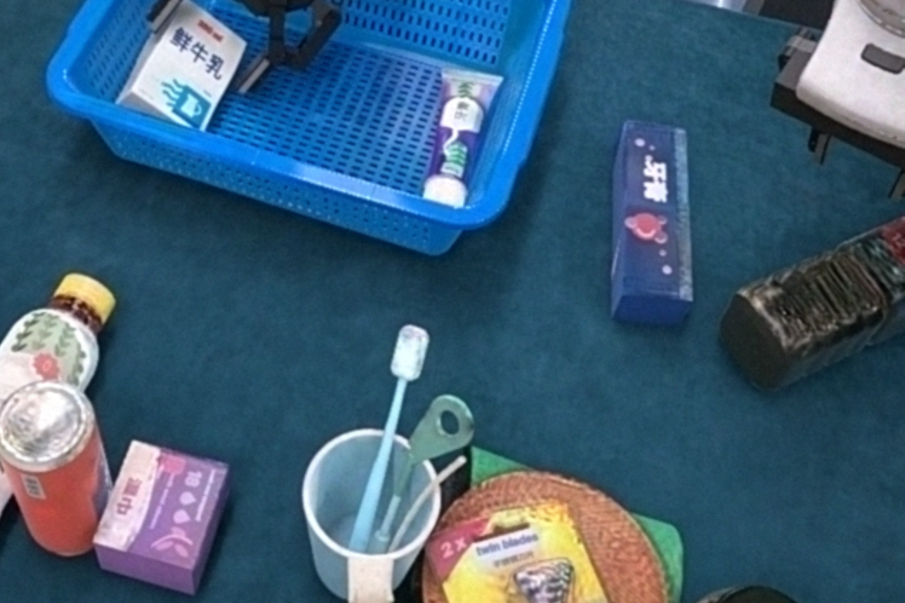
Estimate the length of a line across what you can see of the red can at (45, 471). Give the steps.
Real span ≈ 5.6 cm
Edges: (8, 481), (105, 456)
Span in pixels = √((105 - 8)² + (481 - 456)²) = 100 px
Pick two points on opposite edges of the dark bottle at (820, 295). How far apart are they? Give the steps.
Real span ≈ 7.5 cm
Edges: (805, 260), (847, 356)
Span in pixels = √((847 - 805)² + (356 - 260)²) = 105 px
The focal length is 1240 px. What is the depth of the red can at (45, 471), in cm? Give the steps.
Depth = focal length · real span / span in pixels = 1240 · 5.6 / 100 = 69.4 cm
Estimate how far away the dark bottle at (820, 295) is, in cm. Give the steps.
Depth = focal length · real span / span in pixels = 1240 · 7.5 / 105 = 88.6 cm
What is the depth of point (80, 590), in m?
0.78
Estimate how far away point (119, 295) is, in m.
0.91
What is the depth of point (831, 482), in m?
0.86
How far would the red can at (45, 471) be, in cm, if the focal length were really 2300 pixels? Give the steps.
Depth = focal length · real span / span in pixels = 2300 · 5.6 / 100 = 128.8 cm
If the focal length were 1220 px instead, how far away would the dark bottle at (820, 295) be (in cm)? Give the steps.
Depth = focal length · real span / span in pixels = 1220 · 7.5 / 105 = 87.1 cm
